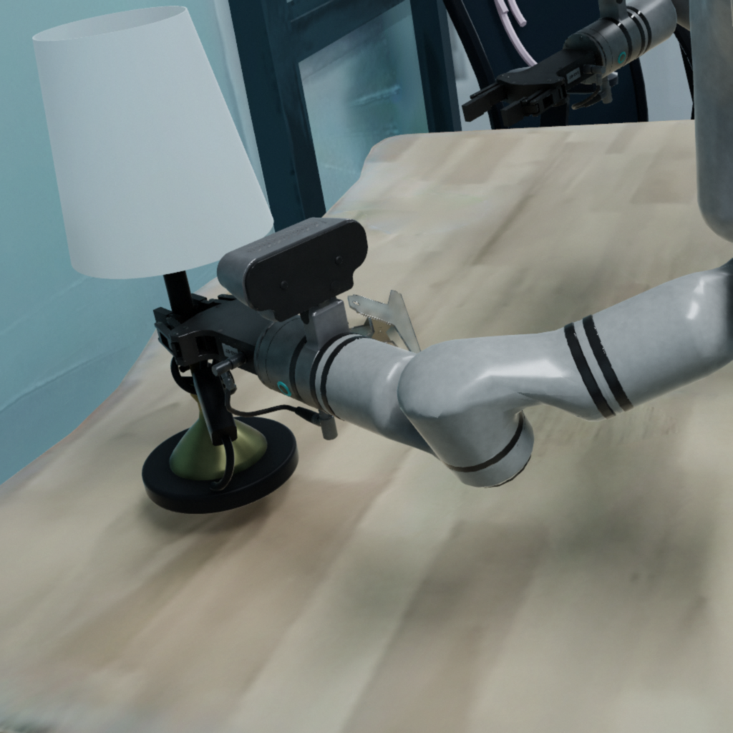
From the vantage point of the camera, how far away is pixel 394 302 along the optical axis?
127.9 cm

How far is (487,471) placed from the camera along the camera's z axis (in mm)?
654

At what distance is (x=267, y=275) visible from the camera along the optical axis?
689 mm

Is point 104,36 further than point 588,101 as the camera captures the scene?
No

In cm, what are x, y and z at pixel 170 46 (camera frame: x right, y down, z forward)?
(-13.5, -22.1, 77.4)

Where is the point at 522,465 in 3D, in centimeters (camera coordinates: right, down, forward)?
(9.2, 5.8, 66.2)

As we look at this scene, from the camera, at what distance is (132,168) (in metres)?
0.78

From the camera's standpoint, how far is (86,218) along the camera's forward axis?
0.81 m

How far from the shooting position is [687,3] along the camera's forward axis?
1258 mm

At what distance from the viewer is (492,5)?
98.24 inches

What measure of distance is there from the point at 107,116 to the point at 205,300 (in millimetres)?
180

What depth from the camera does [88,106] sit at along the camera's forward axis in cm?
76.9

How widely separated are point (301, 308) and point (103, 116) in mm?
201

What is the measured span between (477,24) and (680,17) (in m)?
1.23

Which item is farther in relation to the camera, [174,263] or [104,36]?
[174,263]

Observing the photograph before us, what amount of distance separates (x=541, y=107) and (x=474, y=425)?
580mm

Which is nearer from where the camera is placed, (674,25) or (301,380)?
(301,380)
